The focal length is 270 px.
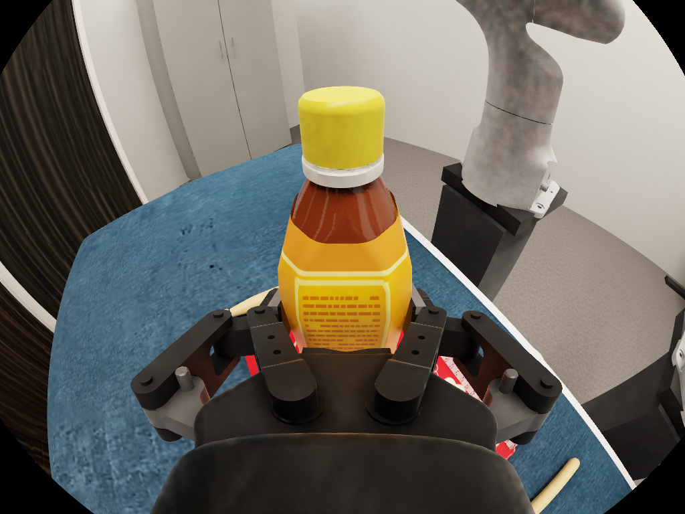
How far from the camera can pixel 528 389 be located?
0.198ft

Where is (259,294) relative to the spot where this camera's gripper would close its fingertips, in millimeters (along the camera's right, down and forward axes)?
(-91, 17, 119)

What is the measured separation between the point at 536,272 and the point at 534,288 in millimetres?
121

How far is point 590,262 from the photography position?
116.0 centimetres

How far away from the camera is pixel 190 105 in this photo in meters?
1.382

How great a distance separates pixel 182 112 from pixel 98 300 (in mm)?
1627

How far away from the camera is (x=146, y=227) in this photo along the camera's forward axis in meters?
0.410

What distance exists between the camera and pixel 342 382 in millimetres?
72

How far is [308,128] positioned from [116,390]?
345 millimetres

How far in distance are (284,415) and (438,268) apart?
28.2cm

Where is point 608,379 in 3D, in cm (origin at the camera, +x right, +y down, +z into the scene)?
(122.0, 56.3, 69.0)

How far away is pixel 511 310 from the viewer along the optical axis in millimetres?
1028

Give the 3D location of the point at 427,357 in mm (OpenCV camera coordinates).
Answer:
(25, 30, 73)

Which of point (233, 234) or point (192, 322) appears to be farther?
point (233, 234)

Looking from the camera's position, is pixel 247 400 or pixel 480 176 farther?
pixel 480 176

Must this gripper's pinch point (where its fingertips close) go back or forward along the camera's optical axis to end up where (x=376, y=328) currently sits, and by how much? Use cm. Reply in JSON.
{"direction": "back", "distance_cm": 4.4}

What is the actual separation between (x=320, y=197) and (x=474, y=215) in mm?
376

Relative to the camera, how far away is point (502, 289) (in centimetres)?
110.9

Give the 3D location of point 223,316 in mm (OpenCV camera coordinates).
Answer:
(-51, 26, 106)

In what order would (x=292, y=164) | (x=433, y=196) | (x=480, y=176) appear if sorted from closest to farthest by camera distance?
(x=480, y=176) → (x=292, y=164) → (x=433, y=196)

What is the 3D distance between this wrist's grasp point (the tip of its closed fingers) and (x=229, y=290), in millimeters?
201

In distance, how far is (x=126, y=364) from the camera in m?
0.228

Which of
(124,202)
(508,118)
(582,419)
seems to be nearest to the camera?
(582,419)

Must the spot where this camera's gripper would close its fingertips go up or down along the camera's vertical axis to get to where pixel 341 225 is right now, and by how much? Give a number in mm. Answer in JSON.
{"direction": "up", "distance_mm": 34}

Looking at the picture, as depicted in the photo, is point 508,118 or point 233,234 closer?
point 508,118

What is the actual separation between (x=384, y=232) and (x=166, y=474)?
284 millimetres

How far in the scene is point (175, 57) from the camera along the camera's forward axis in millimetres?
1111
